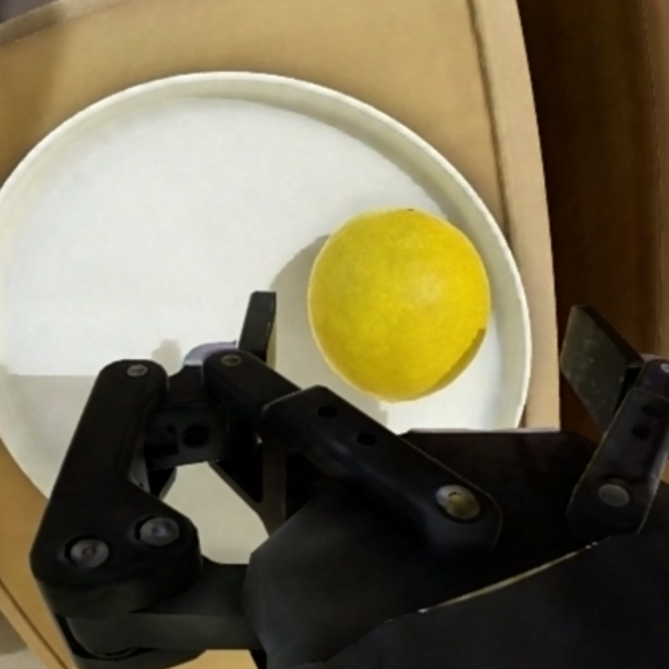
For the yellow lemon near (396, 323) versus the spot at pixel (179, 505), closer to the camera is the yellow lemon near (396, 323).
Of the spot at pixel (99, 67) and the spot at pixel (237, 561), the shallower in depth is the spot at pixel (99, 67).
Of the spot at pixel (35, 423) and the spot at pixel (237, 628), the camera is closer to the spot at pixel (237, 628).
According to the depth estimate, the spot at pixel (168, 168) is 23.0 centimetres from the camera.
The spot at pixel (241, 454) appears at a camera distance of 12.4 centimetres.
